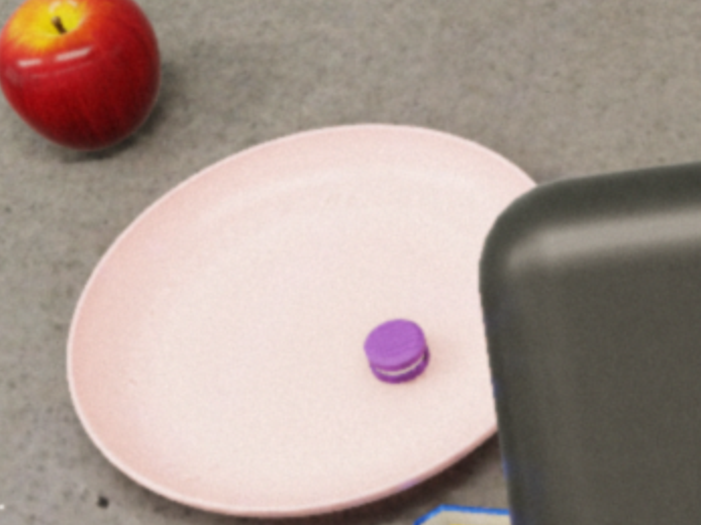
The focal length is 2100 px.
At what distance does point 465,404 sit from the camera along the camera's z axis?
0.932 metres

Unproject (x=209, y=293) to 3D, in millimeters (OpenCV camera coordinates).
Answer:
(-68, 15, 1019)

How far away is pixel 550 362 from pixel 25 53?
741mm

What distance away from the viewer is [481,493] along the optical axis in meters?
0.906

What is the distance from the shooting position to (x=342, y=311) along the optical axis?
0.990 meters

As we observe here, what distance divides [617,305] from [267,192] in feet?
2.281

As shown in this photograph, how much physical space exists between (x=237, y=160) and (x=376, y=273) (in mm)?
100

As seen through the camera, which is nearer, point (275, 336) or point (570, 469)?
point (570, 469)

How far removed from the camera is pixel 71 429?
989 millimetres

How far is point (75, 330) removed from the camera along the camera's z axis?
99.0cm

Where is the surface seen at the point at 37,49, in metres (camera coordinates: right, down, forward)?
(-0.156, -0.107, 1.069)

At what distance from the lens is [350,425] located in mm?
940

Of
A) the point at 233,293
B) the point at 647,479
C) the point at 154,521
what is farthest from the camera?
the point at 233,293

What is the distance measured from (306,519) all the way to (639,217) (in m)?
0.571

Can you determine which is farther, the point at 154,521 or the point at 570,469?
the point at 154,521

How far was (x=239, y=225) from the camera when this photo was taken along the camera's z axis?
1045mm

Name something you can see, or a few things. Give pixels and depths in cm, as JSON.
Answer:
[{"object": "red apple", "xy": [51, 77], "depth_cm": 106.6}, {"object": "purple macaron", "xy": [388, 342], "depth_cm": 94.5}]

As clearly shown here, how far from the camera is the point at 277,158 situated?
1.052 metres
